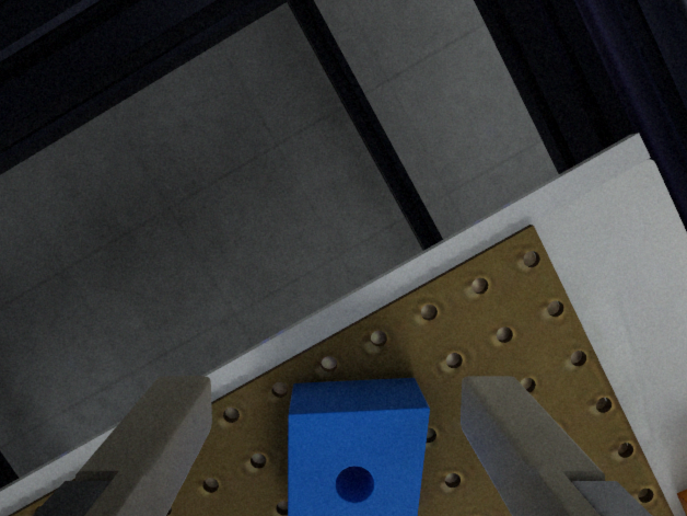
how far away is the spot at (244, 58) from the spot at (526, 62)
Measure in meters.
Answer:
0.992 meters
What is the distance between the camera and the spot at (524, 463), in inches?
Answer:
4.2 inches
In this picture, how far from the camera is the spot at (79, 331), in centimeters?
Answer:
121.9 centimeters
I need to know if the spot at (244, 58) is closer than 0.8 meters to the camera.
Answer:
nope
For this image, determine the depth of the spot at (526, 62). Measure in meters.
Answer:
0.289 meters
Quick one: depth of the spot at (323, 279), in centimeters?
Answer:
122.6 centimeters
